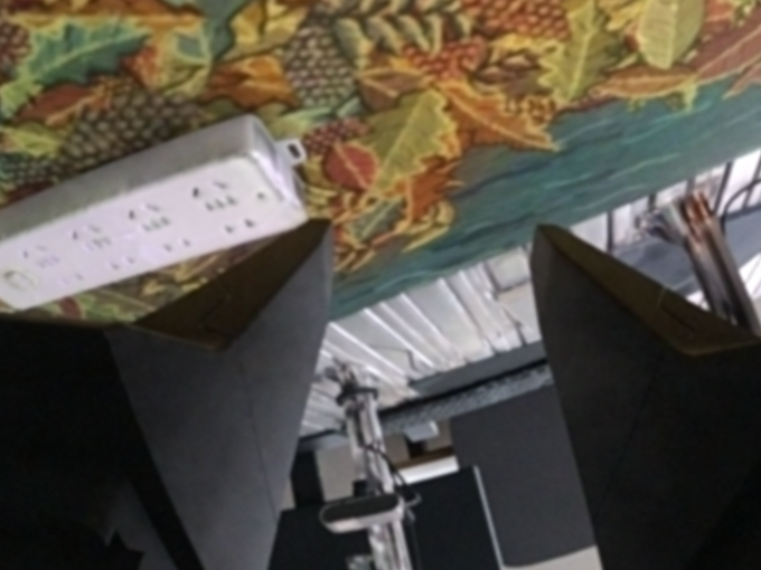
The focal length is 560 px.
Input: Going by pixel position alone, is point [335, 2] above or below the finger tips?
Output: above
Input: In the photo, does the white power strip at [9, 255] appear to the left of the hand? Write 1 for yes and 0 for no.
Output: 1
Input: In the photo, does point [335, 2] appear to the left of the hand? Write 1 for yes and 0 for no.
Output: 1
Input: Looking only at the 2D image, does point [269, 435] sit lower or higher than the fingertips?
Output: lower
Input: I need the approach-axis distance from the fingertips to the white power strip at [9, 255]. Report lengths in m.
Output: 0.149m
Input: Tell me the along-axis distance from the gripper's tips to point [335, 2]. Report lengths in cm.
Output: 16.2cm
